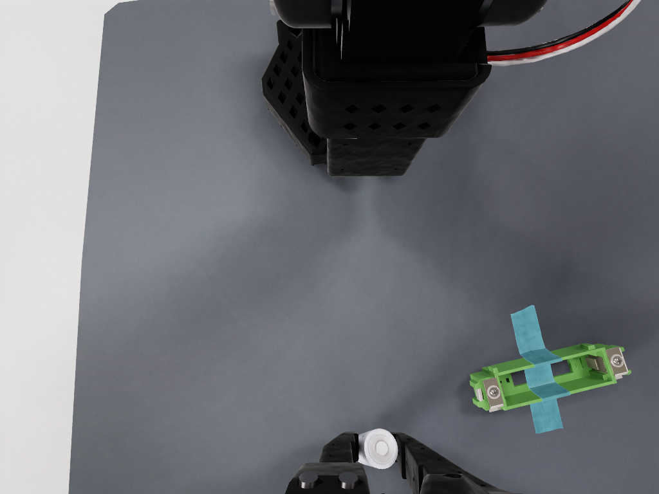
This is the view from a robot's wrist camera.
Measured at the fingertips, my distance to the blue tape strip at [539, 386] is 0.112 meters.
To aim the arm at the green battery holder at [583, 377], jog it 0.134 meters right and 0.019 meters up.
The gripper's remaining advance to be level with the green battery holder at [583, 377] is 0.028 meters.
